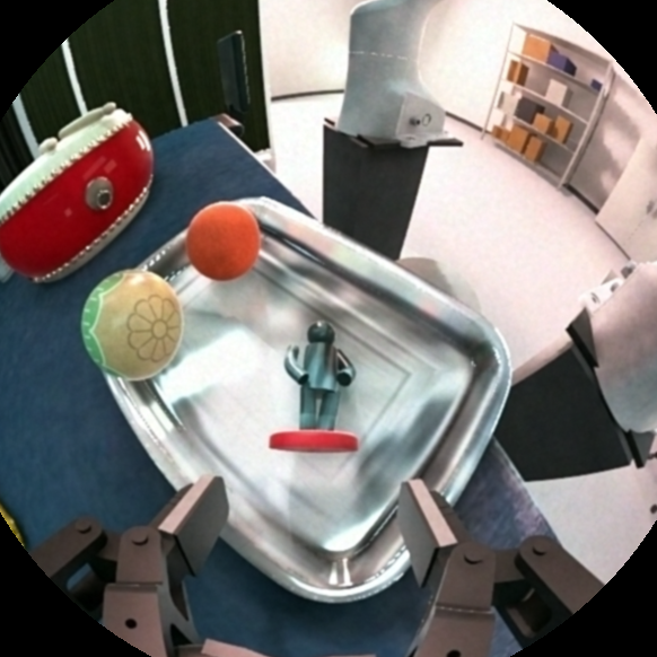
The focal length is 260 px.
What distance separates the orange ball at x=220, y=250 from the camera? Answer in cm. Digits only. 14.3
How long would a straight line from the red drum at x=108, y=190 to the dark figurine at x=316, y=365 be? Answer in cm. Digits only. 25.7
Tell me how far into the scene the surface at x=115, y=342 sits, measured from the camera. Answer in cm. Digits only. 9.8
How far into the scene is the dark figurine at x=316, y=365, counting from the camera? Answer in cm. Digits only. 12.6
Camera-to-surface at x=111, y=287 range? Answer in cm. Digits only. 10.1
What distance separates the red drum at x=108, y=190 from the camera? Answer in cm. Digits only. 16.7
